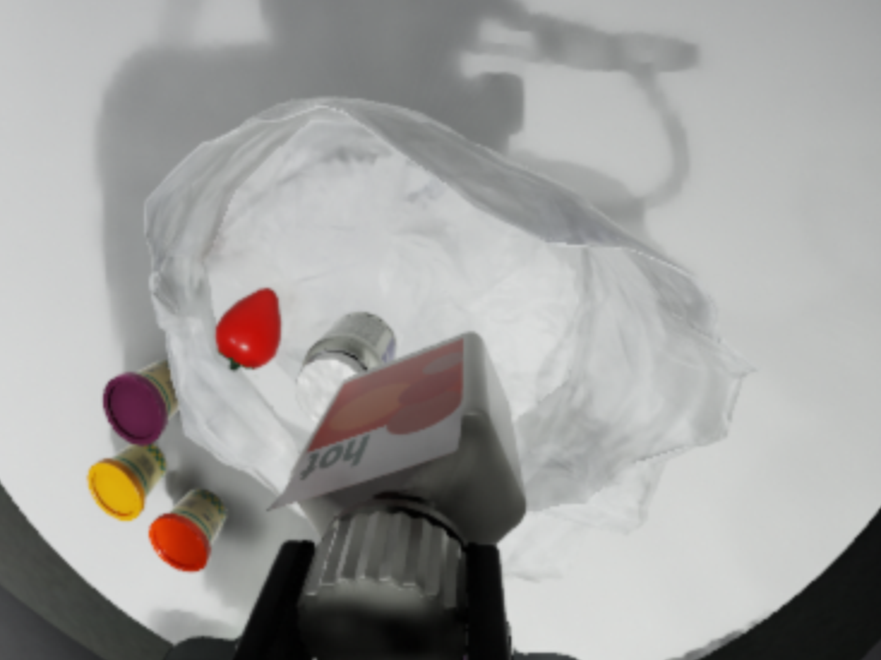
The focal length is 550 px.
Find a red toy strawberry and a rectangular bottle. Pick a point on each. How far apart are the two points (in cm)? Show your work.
Red toy strawberry: pixel (246, 320), depth ≈ 31.2 cm
Rectangular bottle: pixel (459, 454), depth ≈ 11.6 cm
Difference in the image plane ≈ 13.4 cm
Depth difference = 31.2 - 11.6 = 19.6 cm
Straight-line distance = √(difference in the image plane² + depth difference²) = √(13.4² + 19.6²) = 23.7 cm
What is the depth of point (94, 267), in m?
0.344
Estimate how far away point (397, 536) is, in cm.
9.2
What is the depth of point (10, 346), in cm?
36.5
